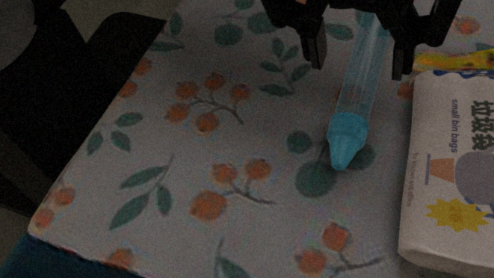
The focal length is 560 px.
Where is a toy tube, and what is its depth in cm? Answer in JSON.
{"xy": [339, 134], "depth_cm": 44.2}
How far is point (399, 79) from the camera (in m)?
0.405
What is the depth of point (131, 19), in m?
1.415
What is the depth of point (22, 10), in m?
0.584
